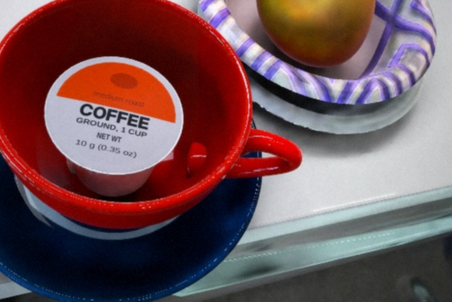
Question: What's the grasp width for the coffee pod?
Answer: I'd estimate 5.0 cm.

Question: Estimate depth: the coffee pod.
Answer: I'd say 13.9 cm.

